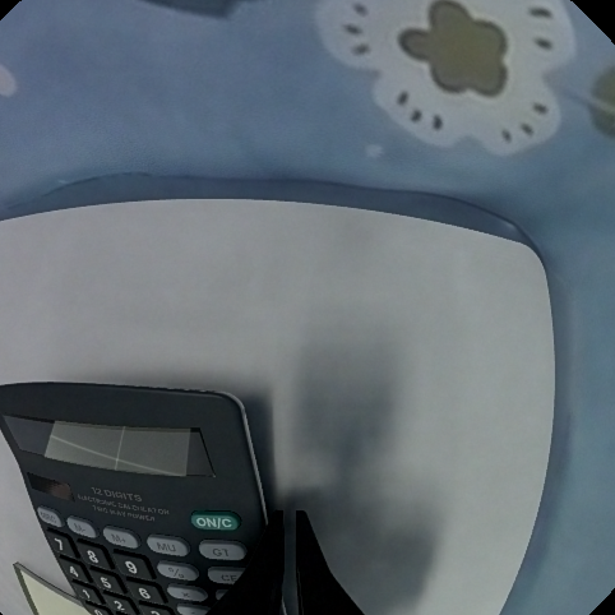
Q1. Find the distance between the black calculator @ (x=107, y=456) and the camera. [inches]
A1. The black calculator @ (x=107, y=456) sits about 2.7 inches away.

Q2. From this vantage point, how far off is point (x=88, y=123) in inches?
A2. Roughly 4.0 inches from the viewpoint.

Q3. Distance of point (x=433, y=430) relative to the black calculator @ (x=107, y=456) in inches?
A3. 5.0 inches or so.

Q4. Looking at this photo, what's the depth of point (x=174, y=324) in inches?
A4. About 4.5 inches from the camera.

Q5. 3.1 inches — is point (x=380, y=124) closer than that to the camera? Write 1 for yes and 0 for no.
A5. 0

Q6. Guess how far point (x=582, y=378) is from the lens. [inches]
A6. 4.3 inches from the camera.

